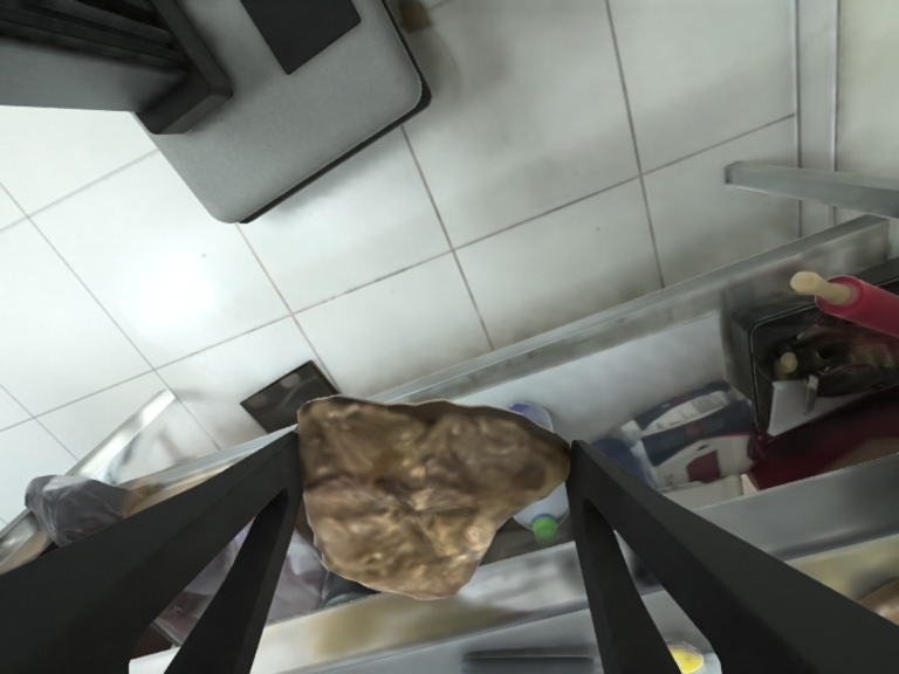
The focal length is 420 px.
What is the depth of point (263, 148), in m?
0.745
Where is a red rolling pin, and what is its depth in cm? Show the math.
Position in the image: (860, 309)
Endpoints: (841, 318), (855, 278)
Size in pixels = sqrt((855 - 841)^2 + (318 - 278)^2) = 42 px
Physical size: about 5.0 cm
Depth = focal length * physical size / size in pixels = 420 * 5.0 / 42 = 50.0 cm
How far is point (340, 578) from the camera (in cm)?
55.1
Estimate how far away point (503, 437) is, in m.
0.105
